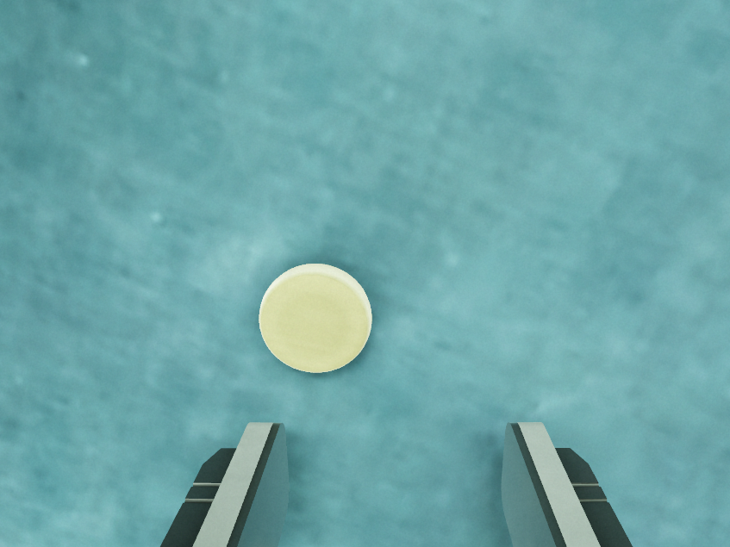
(1) Need to know if the spot at pixel [422, 444] is further from the camera than the spot at pixel [112, 80]. Write 1 for yes and 0 for no.
Solution: 1
(2) How far is the spot at pixel [298, 152] from me, looking through this camera?
Solution: Relative to the camera, the spot at pixel [298, 152] sits at a depth of 12.8 centimeters.
(3) How far is the spot at pixel [264, 155] from the spot at pixel [258, 260]?
Solution: Measured in 3D, the distance from the spot at pixel [264, 155] to the spot at pixel [258, 260] is 2.5 centimeters.
(4) Tell me how far into the scene the spot at pixel [258, 260] sits, measured from the camera.
Solution: From where the picture was taken, the spot at pixel [258, 260] is about 13.7 centimeters away.
